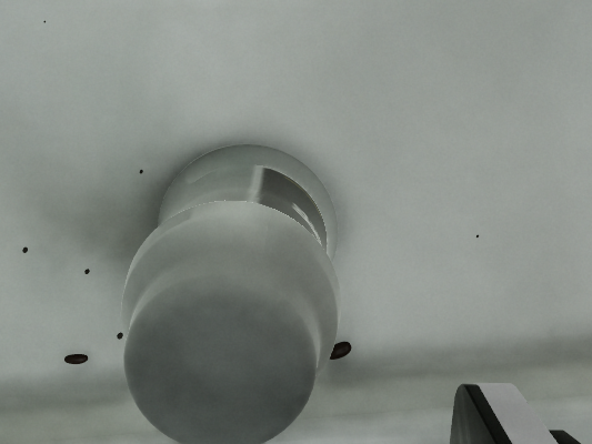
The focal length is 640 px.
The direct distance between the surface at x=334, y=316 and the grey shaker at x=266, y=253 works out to 1.8 centimetres.
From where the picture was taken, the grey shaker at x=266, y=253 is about 9.8 centimetres away.
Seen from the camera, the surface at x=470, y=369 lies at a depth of 16.3 centimetres.
